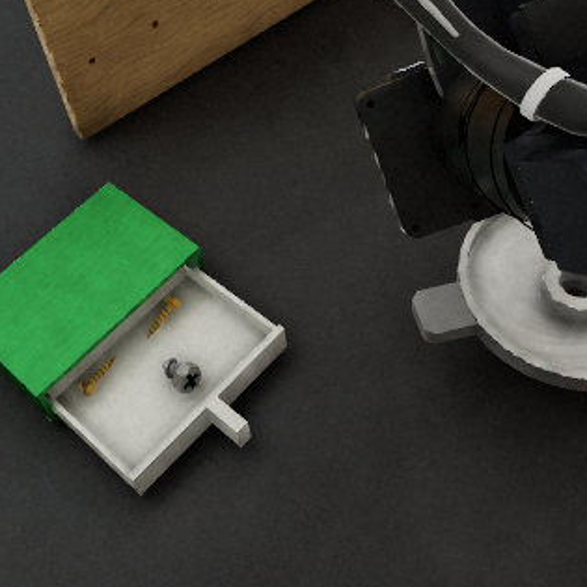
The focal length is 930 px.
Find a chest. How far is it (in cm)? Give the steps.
Location: (109, 313)
Opposite edges: (33, 245), (236, 443)
Apparent span = sqrt((236 - 33)^2 + (443 - 245)^2) = 284 px
Actual span: about 16.7 cm
Distance = focal length * actual span / apparent span = 930 * 16.7 / 284 = 54.7 cm
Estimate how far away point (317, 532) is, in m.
0.46
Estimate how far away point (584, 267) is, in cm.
23.0
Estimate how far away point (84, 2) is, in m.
0.58
